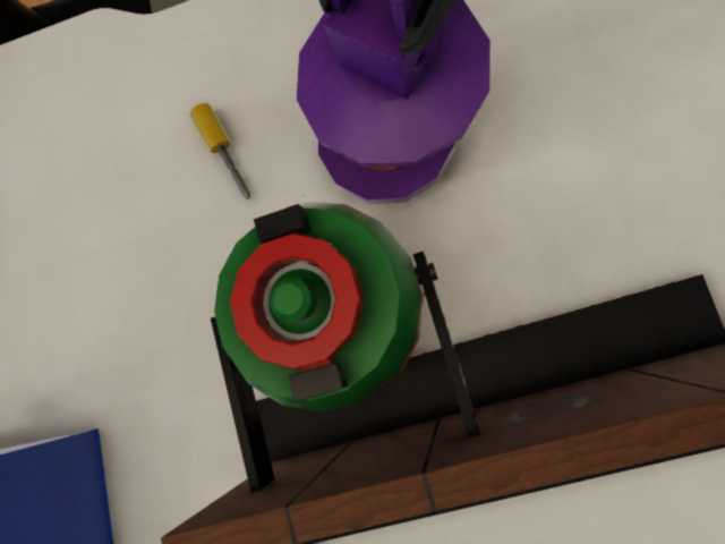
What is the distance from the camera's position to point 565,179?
36.6 centimetres

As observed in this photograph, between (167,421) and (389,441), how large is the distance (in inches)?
7.48

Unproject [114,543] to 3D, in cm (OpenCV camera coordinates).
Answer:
(-19.2, 21.1, 40.1)

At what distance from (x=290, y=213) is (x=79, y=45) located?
1.127ft

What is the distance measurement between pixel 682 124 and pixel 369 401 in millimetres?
289

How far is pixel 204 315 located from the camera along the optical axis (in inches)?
16.06

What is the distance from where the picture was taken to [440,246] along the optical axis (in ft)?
1.241

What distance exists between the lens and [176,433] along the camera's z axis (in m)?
0.402

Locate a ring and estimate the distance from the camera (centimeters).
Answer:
(250, 324), 24.7 centimeters

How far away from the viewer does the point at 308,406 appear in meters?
0.266

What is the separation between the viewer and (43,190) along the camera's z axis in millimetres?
450

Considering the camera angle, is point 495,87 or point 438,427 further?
point 495,87

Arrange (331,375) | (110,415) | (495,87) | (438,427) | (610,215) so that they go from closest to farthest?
(331,375)
(438,427)
(610,215)
(495,87)
(110,415)

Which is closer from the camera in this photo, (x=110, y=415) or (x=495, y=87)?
(x=495, y=87)

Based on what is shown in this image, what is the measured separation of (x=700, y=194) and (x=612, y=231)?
6.1 cm

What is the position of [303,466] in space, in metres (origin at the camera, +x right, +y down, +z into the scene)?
(-0.037, 0.120, 0.318)

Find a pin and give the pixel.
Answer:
(206, 120)

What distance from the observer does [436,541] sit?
0.356 metres

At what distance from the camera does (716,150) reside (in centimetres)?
34.9
